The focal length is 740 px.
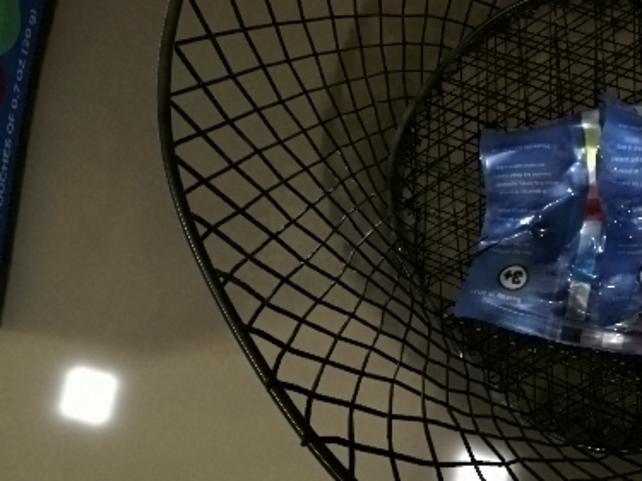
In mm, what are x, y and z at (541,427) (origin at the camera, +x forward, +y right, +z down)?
(228, 68, 58)

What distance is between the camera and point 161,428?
268 millimetres

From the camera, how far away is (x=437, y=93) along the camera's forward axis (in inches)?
10.28

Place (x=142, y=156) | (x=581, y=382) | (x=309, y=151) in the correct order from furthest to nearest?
(x=142, y=156) > (x=309, y=151) > (x=581, y=382)

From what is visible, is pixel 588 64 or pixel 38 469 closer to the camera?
pixel 588 64

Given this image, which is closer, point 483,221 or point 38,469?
point 483,221

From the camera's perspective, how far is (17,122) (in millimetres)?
306

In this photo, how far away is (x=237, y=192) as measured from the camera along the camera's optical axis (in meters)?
0.278

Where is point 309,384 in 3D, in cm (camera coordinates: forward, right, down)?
(25.5, -0.4, 5.0)

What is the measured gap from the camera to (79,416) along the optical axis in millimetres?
279

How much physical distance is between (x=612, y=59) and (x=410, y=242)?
89 mm

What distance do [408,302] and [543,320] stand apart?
4.6 cm

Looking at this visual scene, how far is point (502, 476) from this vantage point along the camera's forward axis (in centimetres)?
23.0

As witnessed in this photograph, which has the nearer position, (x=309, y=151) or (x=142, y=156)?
(x=309, y=151)

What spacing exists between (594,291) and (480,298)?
34mm

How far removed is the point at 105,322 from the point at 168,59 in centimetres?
14.6

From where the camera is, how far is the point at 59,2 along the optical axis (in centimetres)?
32.2

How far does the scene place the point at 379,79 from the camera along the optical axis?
0.270m

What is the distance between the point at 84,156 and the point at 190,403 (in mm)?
112

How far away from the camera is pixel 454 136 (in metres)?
0.257

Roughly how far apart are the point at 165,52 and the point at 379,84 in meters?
0.117

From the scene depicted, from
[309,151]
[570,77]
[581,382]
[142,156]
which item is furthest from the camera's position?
[142,156]

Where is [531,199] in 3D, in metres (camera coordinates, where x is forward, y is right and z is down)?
(0.235, 0.067, -0.013)
